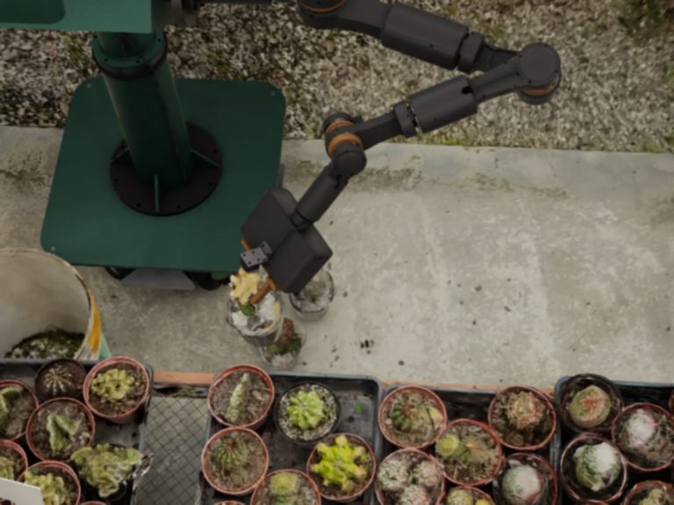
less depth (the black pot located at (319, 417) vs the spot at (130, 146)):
the black pot located at (319, 417)
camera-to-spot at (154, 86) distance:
7.2 ft
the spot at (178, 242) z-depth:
8.1 ft
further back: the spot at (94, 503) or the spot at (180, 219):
the spot at (180, 219)
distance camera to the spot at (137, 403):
5.7 ft
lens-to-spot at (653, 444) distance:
5.4 ft
